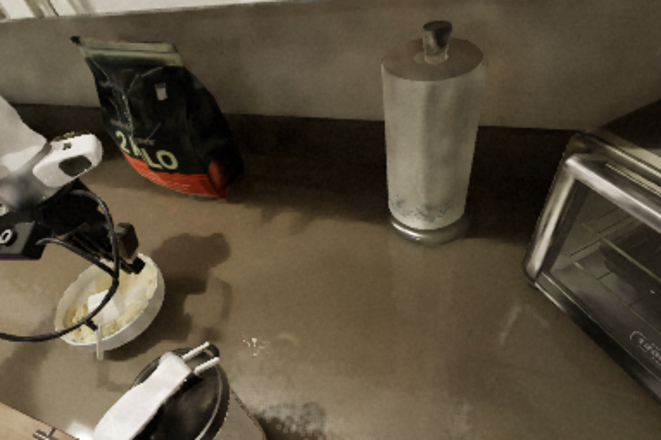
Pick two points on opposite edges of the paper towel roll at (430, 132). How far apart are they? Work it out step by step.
True span ≈ 12.3 cm
Endpoints: (385, 132), (475, 132)
Apparent span = 475 - 385 = 90 px
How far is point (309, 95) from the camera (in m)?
0.752
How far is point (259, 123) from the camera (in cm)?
82.6
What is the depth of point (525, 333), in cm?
50.4
